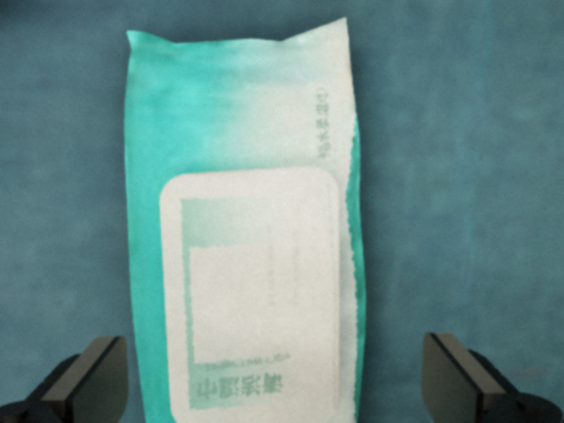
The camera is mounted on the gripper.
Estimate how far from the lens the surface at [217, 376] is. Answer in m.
0.201 meters
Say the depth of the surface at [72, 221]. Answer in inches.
9.2 inches
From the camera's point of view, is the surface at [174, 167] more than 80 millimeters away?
yes
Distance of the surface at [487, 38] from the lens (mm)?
223 millimeters
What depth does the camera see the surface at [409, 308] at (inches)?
9.5 inches
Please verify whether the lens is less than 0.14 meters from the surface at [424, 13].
no
